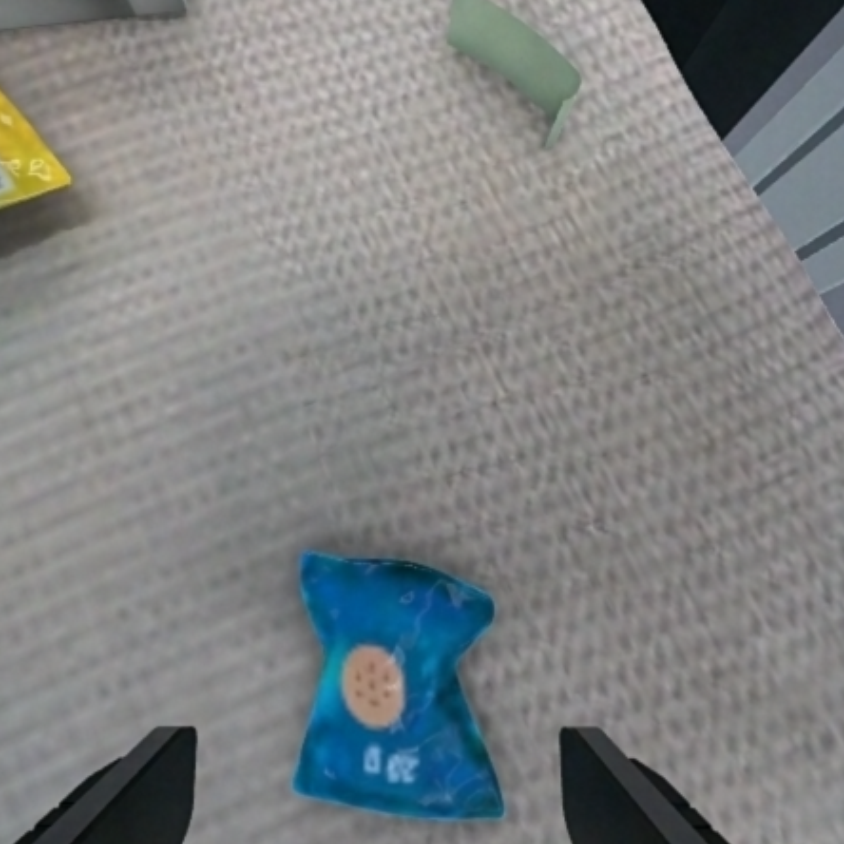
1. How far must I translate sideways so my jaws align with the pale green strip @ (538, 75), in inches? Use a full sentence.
Lining my fingers up with the pale green strip takes a sideways move of 2.6 inches to the right.
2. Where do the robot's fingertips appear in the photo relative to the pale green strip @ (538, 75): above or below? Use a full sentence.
In the photo, the robot's fingertips are below the pale green strip @ (538, 75).
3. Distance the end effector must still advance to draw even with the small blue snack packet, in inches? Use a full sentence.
The forward offset of the small blue snack packet from the gripper's fingertips along the gripper's pointing direction is 1.4 inches.
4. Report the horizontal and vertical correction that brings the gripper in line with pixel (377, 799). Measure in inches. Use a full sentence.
Getting the TCP in line with pixel (377, 799) takes 0.1 inches to the left and 1.5 inches down.
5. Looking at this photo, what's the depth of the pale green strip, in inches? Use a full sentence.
The pale green strip has a depth from the camera of 5.9 inches.
